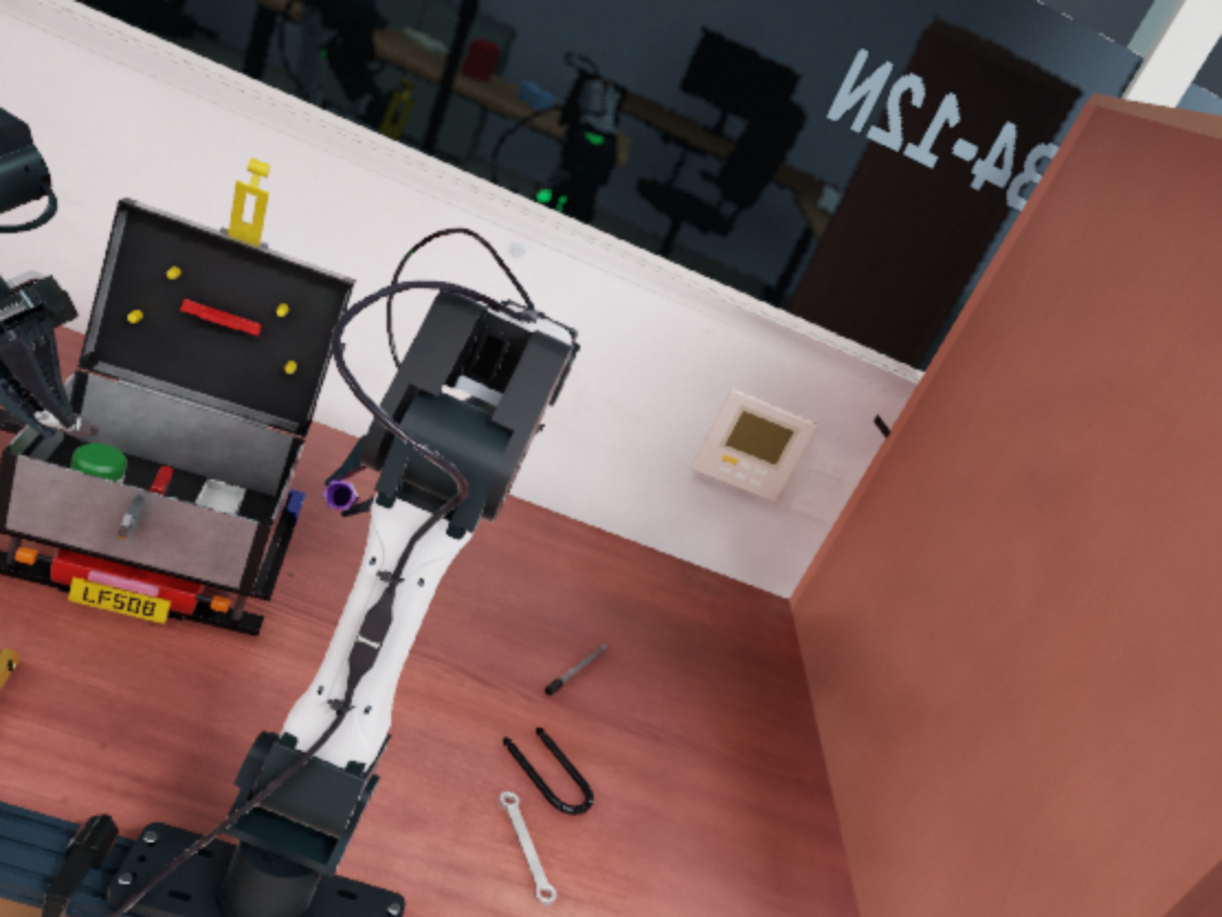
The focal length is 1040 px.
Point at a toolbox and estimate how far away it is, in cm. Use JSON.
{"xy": [238, 319], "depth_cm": 103.3}
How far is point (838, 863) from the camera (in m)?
1.105
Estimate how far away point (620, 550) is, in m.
1.466
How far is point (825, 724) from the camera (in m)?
1.283
